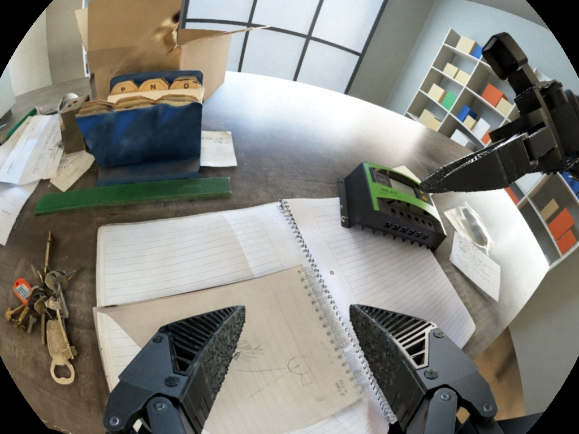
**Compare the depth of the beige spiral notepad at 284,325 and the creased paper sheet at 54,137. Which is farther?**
the creased paper sheet

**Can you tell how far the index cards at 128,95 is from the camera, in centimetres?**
22.9 cm

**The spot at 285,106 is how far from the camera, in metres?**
0.507 m

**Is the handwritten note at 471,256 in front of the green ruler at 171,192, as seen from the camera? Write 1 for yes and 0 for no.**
0

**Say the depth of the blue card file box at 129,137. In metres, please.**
0.206 m

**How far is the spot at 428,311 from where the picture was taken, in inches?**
9.5 in

